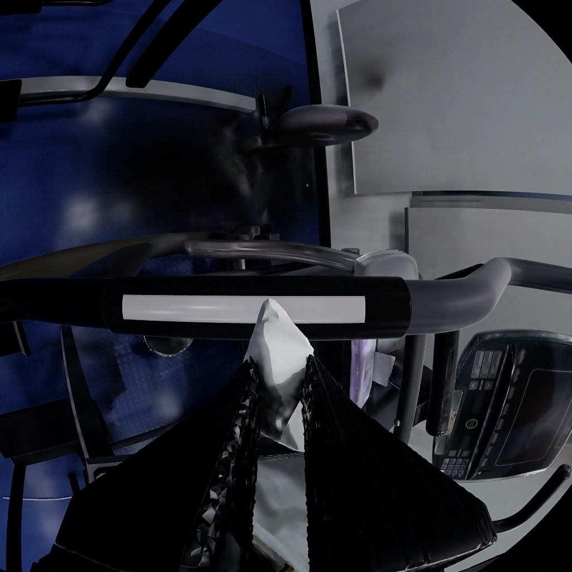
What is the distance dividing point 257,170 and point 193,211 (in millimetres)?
485

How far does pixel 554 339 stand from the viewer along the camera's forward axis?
13.98 inches

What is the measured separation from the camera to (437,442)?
0.485 metres

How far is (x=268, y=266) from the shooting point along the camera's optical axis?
2.679 ft

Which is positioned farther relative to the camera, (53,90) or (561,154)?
(561,154)

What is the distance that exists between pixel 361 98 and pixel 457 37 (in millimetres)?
718

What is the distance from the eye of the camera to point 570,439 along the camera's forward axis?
89.3cm

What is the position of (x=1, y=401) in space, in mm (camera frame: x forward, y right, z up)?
(750, -1207, -490)

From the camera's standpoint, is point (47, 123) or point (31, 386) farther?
point (31, 386)

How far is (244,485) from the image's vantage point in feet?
0.231

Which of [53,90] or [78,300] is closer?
[78,300]

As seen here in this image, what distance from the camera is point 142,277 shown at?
182 millimetres

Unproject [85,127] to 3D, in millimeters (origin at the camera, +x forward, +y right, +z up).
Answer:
(908, -849, 671)

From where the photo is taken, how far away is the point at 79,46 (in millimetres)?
755

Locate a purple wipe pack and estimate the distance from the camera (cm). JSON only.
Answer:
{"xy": [381, 368], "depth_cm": 67.5}

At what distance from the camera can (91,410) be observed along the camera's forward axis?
437mm

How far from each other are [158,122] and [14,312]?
4.278ft

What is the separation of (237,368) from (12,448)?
1277 mm
